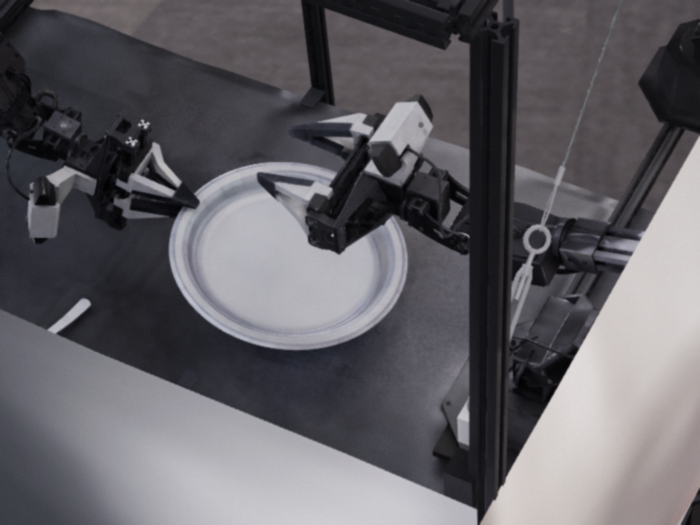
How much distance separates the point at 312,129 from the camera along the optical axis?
1953 mm

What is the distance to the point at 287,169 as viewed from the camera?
2.22 m

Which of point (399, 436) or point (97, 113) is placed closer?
point (399, 436)

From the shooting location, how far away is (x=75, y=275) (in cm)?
226.1

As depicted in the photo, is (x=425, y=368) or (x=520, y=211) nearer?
(x=520, y=211)

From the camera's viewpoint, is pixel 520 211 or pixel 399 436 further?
pixel 399 436

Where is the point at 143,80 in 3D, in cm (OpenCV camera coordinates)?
(-26.1, -23.0, 245.6)

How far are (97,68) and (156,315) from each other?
415 mm

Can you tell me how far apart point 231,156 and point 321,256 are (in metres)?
0.25

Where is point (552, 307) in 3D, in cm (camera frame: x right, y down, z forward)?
(20.6, 4.6, 197.6)

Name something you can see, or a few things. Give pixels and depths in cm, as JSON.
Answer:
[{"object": "fork", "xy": [64, 322], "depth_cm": 221.3}]

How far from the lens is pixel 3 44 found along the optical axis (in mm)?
2156

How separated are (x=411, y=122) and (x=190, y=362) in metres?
0.48

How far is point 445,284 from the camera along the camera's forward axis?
2.21 meters

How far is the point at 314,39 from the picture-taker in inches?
92.62

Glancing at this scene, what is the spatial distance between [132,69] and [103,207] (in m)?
0.30

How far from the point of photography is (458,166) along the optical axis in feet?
7.64

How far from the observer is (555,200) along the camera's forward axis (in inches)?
89.89
